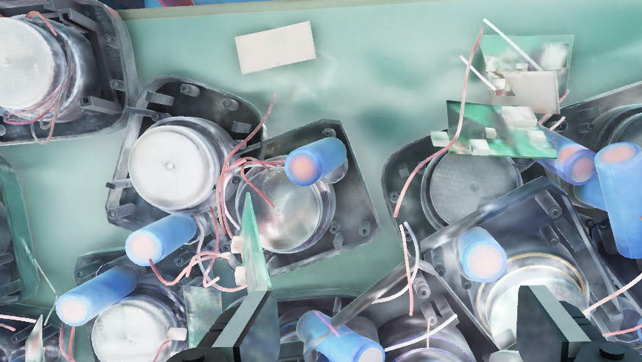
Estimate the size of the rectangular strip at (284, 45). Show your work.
Physical size ≈ 5.1 cm
Opposite edges: (238, 56), (313, 39)
Size in the image = √((313 − 238)² + (56 − 39)²) = 77 px
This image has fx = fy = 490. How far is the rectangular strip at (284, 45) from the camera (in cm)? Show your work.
Depth = focal length × physical size / size in the image = 490 × 5.1 / 77 = 32.5 cm
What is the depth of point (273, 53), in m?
0.331
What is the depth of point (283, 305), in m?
0.365
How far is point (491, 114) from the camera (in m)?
0.291
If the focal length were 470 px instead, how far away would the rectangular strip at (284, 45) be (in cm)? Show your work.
Depth = focal length × physical size / size in the image = 470 × 5.1 / 77 = 31.1 cm
